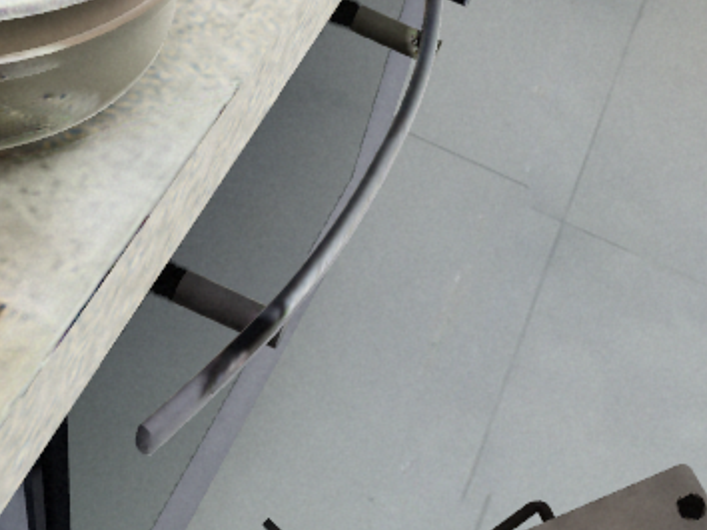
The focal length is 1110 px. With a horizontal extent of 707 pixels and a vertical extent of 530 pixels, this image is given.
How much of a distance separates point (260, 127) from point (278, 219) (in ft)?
0.588

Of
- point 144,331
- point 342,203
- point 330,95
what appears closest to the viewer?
point 144,331

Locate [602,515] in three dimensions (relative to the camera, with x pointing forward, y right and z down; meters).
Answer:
(0.206, 0.047, 0.047)

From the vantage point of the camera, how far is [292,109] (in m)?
0.628

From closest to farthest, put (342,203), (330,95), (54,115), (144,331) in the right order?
(54,115), (144,331), (330,95), (342,203)

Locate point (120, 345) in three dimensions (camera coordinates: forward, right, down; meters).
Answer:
(0.493, -0.102, 0.035)

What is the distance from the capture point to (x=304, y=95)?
2.111ft

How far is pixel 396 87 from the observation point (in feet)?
3.882

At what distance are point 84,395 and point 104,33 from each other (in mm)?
193

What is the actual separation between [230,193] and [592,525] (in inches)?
15.34

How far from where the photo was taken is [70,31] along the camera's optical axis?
0.315 meters

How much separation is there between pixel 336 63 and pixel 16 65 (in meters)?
0.396

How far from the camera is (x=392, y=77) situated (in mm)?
1113

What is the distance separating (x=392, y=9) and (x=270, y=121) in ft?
0.883

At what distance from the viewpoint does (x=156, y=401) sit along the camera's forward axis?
622 millimetres

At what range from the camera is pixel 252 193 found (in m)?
0.624

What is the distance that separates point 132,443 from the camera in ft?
2.000

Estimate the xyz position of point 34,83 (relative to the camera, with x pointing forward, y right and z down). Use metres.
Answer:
(0.338, -0.095, -0.054)

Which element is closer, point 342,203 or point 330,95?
point 330,95

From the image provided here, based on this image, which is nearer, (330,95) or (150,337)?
(150,337)

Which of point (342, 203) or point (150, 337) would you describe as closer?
point (150, 337)

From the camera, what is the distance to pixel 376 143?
4.047ft

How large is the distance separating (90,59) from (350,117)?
0.518 m
